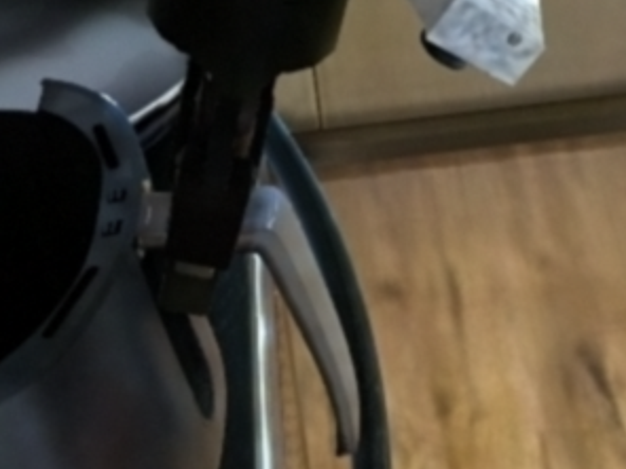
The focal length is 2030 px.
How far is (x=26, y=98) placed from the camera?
131.2cm

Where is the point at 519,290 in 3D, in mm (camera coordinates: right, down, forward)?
(274, 75, 2738)

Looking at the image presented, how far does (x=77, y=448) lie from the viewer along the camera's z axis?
0.788m

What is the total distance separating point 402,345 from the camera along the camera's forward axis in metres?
2.667

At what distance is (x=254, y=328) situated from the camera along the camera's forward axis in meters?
1.124

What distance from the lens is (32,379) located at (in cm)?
76.5

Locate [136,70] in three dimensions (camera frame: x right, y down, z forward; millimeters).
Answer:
(-115, -107, 1325)

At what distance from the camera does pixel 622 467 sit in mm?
2426

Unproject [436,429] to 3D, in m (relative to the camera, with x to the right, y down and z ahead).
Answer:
(0.153, 0.242, 2.519)

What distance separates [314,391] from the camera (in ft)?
8.550

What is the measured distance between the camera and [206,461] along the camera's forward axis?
881mm

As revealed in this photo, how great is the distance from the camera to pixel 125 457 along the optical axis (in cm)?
81.3
